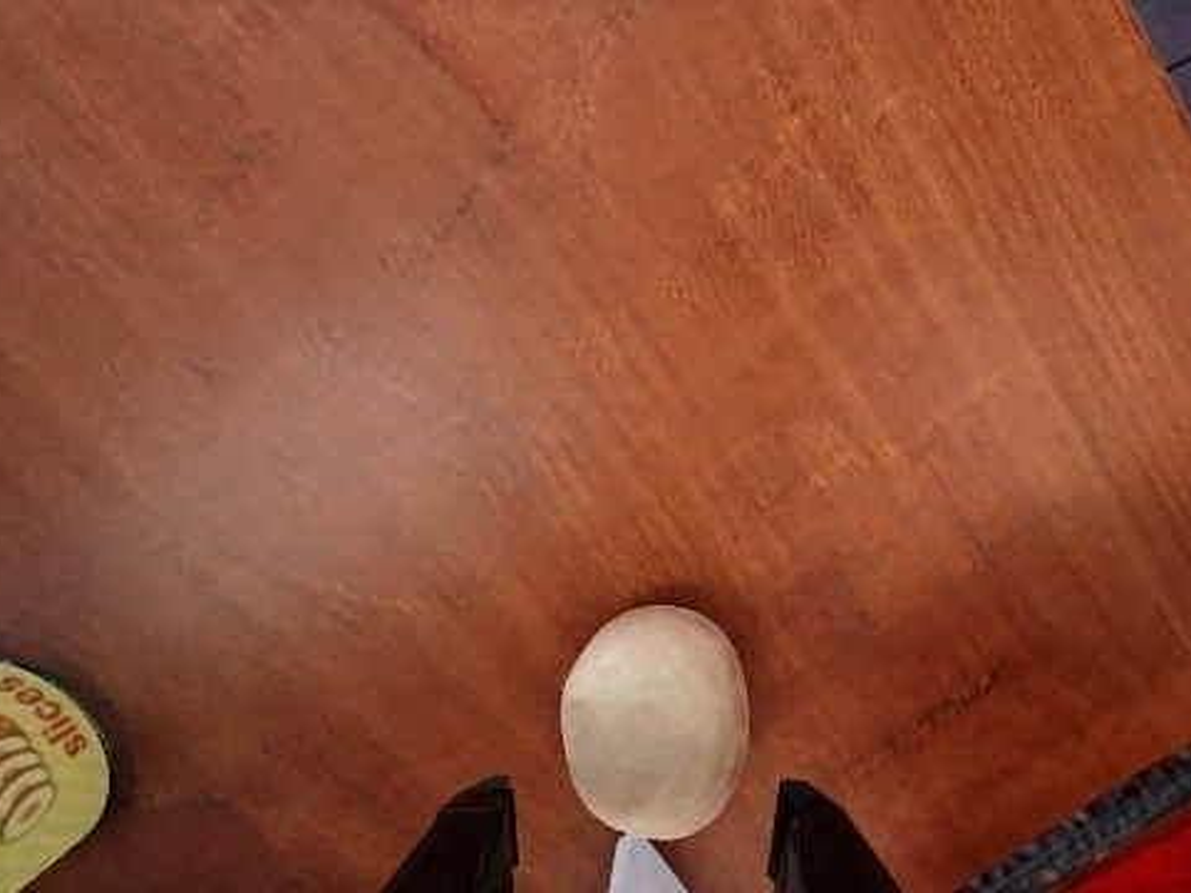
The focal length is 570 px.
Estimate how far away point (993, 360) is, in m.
0.140
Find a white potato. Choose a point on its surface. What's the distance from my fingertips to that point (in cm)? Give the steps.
Where the fingertips would meet: pixel (647, 807), depth ~ 11.4 cm
White potato: pixel (636, 772), depth ~ 12.2 cm
Forward = object depth - fingertip depth = 12.2 - 11.4 = 0.8 cm
Right of the fingertips ~ -0.3 cm
Down from the fingertips ~ -0.2 cm
Total distance = sqrt(forward**2 + right**2 + down**2) = sqrt(0.8**2 + (-0.3)**2 + (-0.2)**2) = 0.9 cm
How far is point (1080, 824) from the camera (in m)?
0.121
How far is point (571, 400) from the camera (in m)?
0.143
